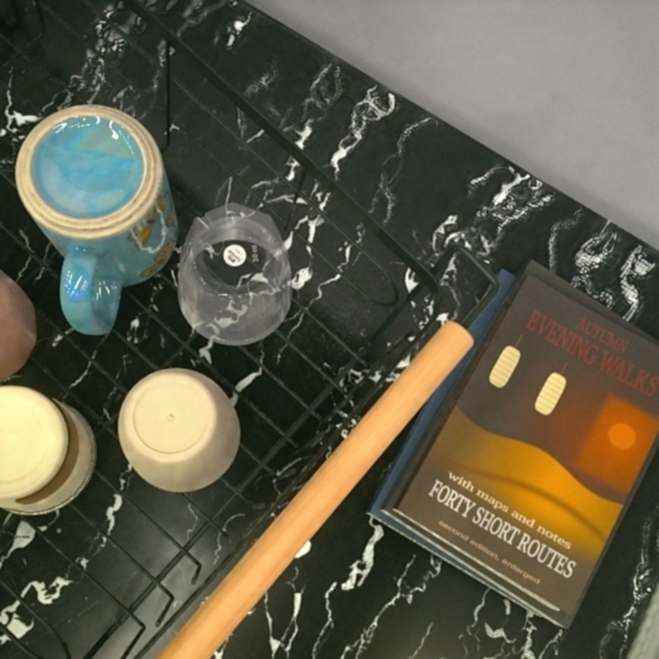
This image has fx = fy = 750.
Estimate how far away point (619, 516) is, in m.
0.543
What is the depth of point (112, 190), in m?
0.443
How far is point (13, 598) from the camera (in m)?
0.514
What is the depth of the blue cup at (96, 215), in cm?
44.9
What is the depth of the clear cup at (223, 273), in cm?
49.1
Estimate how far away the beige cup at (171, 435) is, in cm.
45.1
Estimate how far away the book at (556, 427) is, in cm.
54.5
